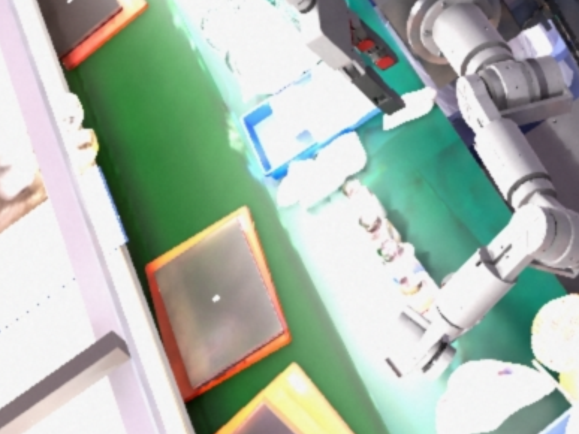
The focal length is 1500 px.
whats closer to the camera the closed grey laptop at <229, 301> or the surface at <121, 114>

The closed grey laptop at <229, 301>.

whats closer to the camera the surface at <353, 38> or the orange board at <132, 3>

The surface at <353, 38>.

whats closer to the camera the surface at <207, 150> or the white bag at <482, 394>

The white bag at <482, 394>.

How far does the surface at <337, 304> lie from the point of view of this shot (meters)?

2.98 m.

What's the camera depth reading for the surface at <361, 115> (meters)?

3.18 m.

